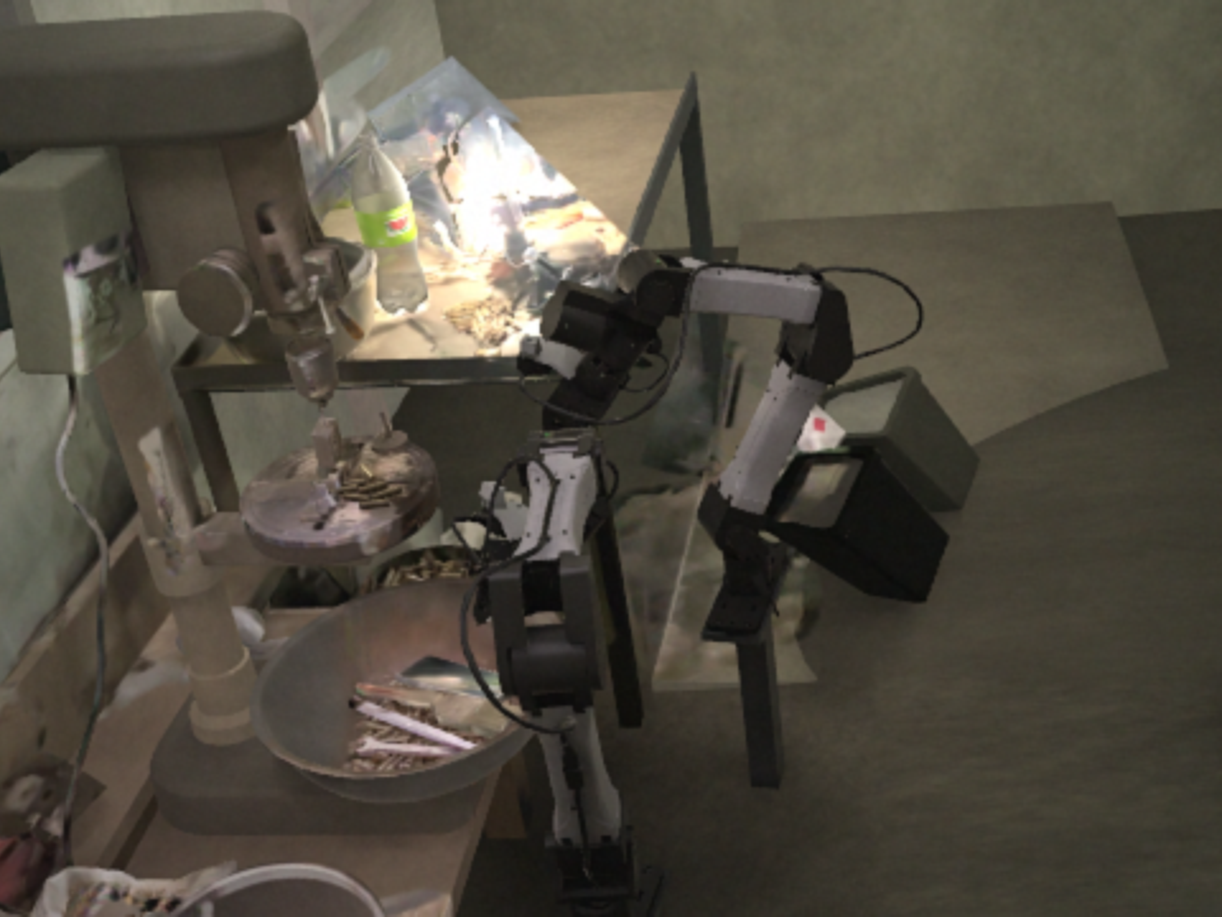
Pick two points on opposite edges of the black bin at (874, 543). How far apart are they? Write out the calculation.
True size ≈ 18.8 cm
Edge pixels: (832, 572), (893, 471)
Apparent size = √((893 − 832)² + (572 − 471)²) = 118 px
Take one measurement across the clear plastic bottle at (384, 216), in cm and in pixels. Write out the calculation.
True size ≈ 26.4 cm
Edge pixels: (364, 135), (408, 310)
Apparent size = √((408 − 364)² + (310 − 135)²) = 180 px
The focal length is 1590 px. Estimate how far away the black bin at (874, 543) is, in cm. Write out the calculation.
Distance from the camera = focal length × true size ÷ apparent size = 1590 × 18.8 ÷ 118 = 253.3 cm
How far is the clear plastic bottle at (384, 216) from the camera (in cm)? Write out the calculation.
Distance from the camera = focal length × true size ÷ apparent size = 1590 × 26.4 ÷ 180 = 233.2 cm
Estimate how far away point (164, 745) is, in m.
1.901
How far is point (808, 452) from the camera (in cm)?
248.3
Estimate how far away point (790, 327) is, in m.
2.007
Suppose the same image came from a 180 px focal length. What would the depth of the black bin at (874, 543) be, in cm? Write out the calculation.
Distance from the camera = focal length × true size ÷ apparent size = 180 × 18.8 ÷ 118 = 28.7 cm
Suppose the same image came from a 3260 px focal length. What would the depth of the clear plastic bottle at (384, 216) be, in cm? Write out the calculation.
Distance from the camera = focal length × true size ÷ apparent size = 3260 × 26.4 ÷ 180 = 478.1 cm
